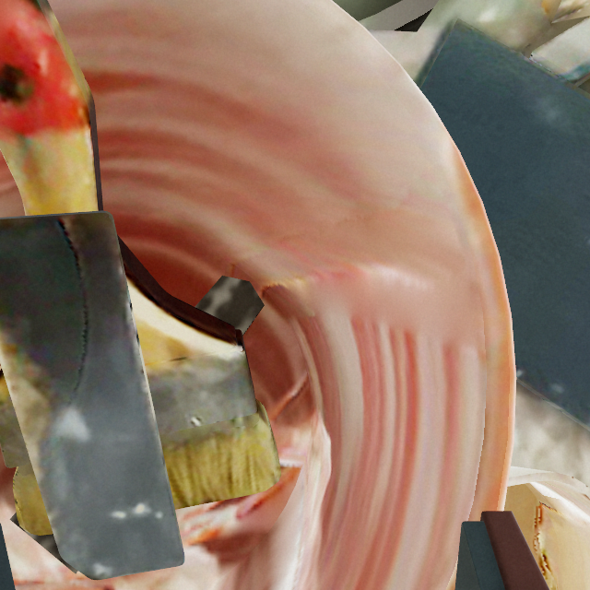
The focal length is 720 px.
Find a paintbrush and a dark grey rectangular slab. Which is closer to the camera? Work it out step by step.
Paintbrush: at (46, 110), depth ≈ 21.2 cm
Dark grey rectangular slab: at (110, 469), depth ≈ 26.5 cm
Compare the depths: 21.2 < 26.5
Closer: paintbrush
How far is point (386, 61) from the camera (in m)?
0.180
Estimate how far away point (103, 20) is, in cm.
22.5
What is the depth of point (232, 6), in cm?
20.2
